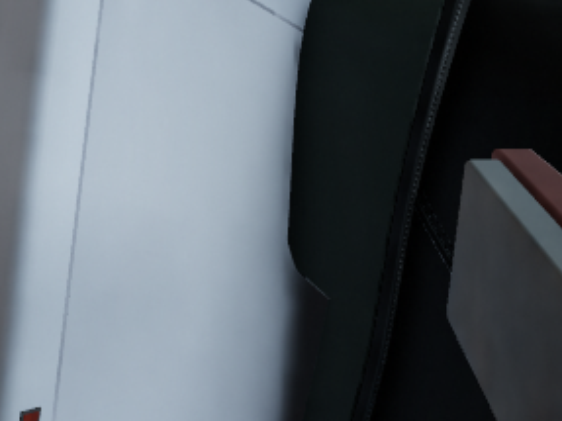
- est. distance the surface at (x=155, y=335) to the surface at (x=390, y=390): 2.3 inches
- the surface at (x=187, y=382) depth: 5.6 inches
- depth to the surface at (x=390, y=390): 6.5 inches
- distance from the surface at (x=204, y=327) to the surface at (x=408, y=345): 1.8 inches
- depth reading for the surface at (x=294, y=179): 6.7 inches
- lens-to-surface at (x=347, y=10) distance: 6.6 inches
